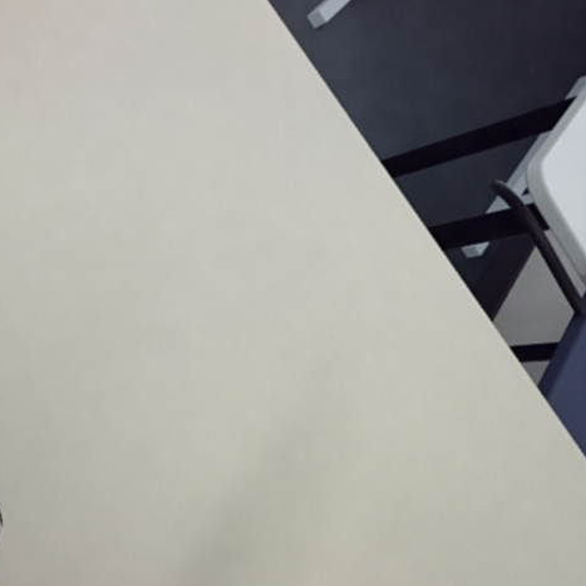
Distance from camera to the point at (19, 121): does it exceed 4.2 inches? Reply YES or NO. YES
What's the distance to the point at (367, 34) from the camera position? Maybe 55.4 inches.
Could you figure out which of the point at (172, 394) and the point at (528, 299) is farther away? It's the point at (528, 299).
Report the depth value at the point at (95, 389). Roughly 8.7 inches.
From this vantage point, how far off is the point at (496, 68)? The camera is 63.3 inches from the point at (496, 68).
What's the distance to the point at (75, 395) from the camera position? The point at (75, 395) sits about 8.5 inches away.
